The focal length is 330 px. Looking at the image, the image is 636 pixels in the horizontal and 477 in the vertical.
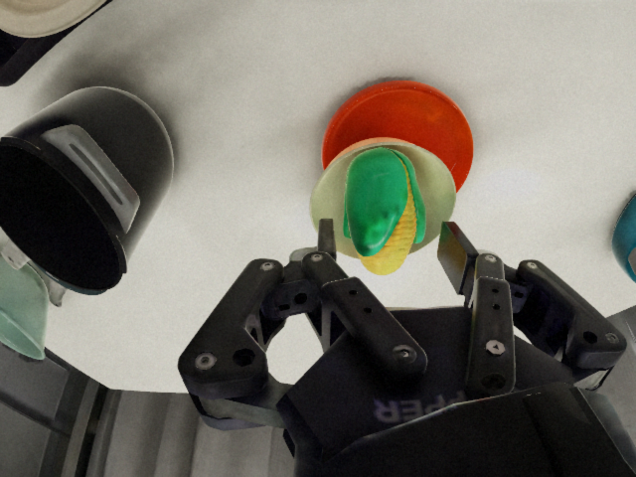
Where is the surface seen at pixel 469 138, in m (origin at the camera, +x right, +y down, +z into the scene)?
(0.089, -0.059, 0.172)

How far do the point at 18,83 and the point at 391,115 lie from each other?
271mm

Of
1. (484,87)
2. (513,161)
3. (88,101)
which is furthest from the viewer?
(513,161)

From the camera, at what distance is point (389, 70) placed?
0.524 ft

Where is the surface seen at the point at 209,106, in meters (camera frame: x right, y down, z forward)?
(-0.065, -0.079, 0.178)

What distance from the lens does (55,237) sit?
183mm

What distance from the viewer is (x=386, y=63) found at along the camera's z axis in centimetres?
15.7

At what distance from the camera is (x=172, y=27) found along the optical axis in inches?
5.59

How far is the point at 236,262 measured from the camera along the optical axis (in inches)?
10.83

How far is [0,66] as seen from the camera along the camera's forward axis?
117 mm

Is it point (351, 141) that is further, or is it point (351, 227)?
point (351, 141)

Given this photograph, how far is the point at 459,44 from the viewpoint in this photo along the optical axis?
5.69 inches

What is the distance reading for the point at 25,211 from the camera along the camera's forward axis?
162 mm

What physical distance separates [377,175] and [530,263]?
0.271 ft

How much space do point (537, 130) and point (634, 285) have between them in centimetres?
33.5

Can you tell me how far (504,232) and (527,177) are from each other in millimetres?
54

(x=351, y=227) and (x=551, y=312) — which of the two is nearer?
(x=551, y=312)
